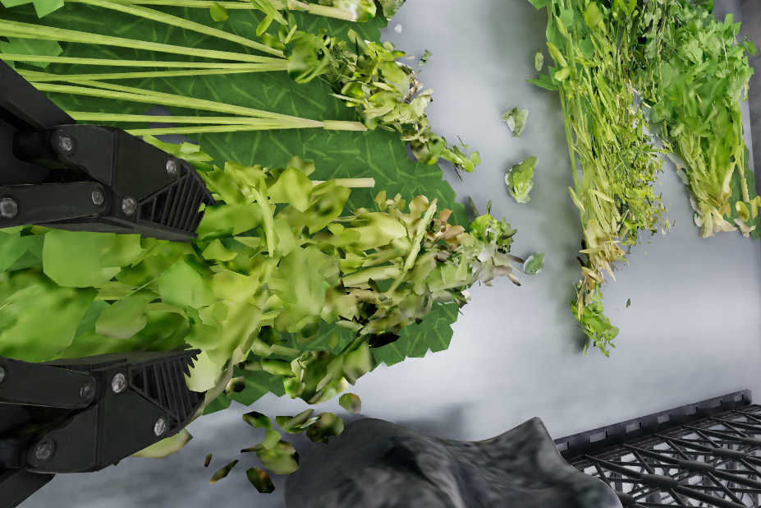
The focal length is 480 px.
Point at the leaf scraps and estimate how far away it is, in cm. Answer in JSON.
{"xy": [515, 116], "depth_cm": 33.9}
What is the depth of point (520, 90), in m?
0.350
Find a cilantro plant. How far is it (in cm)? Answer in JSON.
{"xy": [46, 294], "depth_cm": 14.5}
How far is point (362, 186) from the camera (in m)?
0.265
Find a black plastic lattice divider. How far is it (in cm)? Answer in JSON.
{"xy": [575, 456], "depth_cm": 34.5}
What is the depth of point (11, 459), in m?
0.098
